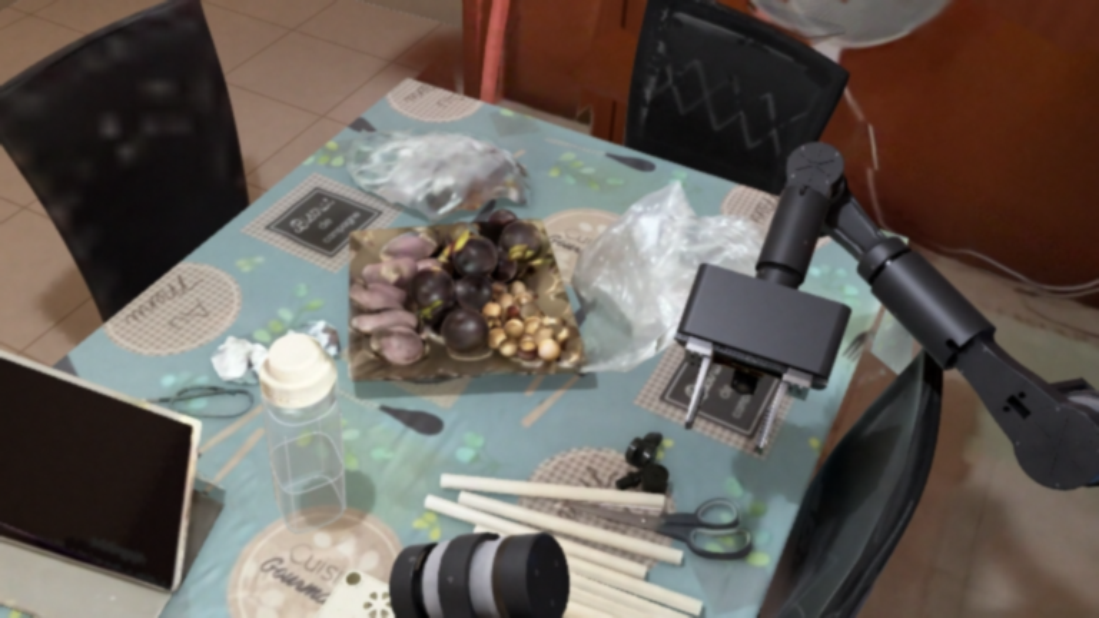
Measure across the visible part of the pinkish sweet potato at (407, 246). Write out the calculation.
Physical size ≈ 7.8 cm
Opposite edges: (380, 246), (439, 246)
Size in the image = 439 − 380 = 59 px
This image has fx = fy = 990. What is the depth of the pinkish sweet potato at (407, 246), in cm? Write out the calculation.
Distance from the camera = focal length × physical size / size in the image = 990 × 7.8 / 59 = 130.9 cm
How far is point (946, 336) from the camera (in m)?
0.898
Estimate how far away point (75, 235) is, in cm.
148.0
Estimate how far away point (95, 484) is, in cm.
99.1
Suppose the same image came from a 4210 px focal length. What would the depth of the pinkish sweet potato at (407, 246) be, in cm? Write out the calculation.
Distance from the camera = focal length × physical size / size in the image = 4210 × 7.8 / 59 = 556.6 cm
